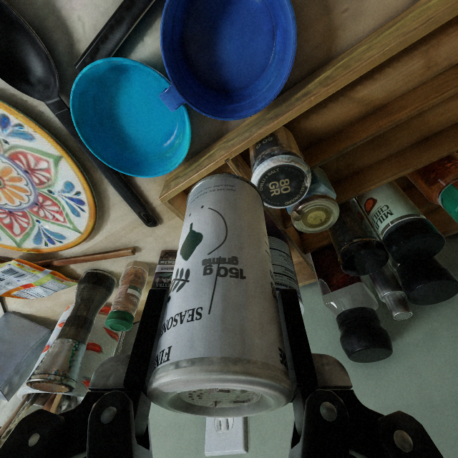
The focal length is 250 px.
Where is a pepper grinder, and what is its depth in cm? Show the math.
Pixel: (85, 305)
Edges: (74, 339), (102, 269)
Apparent size = √((102 − 74)² + (339 − 269)²) = 75 px
True size ≈ 12.6 cm
Depth = focal length × true size / apparent size = 250 × 12.6 / 75 = 42.0 cm
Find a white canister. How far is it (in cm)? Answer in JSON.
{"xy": [226, 208], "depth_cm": 12.6}
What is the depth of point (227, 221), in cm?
11.9
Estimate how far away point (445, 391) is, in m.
0.256
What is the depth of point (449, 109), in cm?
26.5
